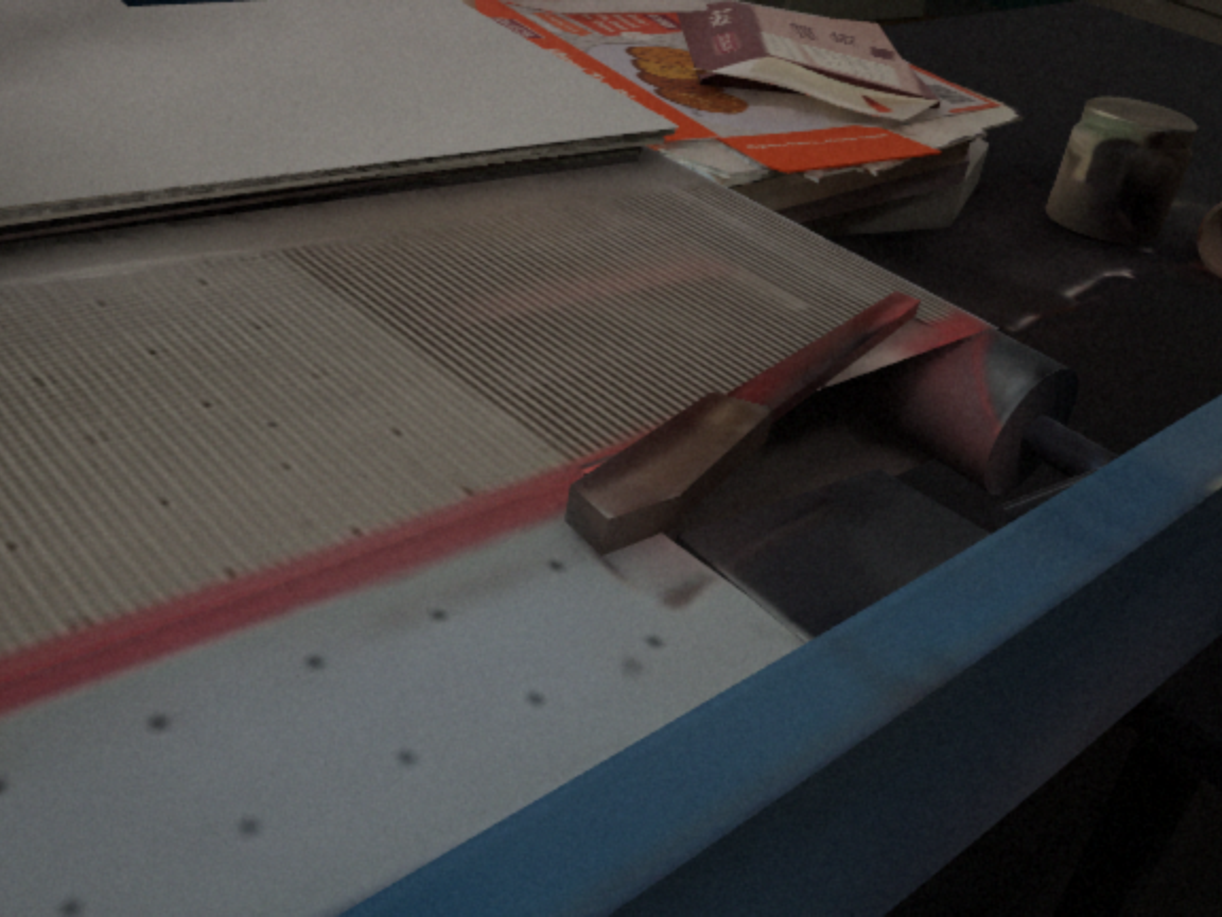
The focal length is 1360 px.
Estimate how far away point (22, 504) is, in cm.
50.5
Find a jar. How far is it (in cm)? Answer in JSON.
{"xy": [1119, 145], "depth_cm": 135.3}
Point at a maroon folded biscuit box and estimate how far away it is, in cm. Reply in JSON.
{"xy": [754, 62], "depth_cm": 122.9}
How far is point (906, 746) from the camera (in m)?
0.445
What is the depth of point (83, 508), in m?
0.507
